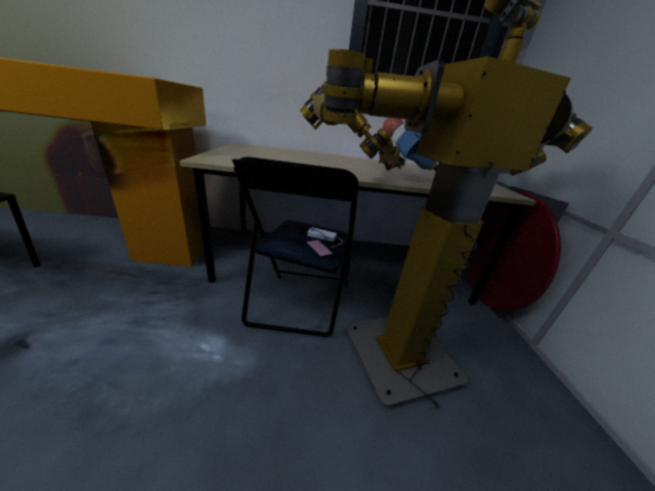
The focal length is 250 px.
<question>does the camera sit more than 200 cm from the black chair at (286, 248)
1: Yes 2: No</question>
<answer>2</answer>
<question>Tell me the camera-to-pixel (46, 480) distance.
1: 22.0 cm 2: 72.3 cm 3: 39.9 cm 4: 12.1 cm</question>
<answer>2</answer>
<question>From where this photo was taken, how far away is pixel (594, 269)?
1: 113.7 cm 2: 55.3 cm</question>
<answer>1</answer>
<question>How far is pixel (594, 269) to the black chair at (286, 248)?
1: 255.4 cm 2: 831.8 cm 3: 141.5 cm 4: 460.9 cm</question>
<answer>3</answer>
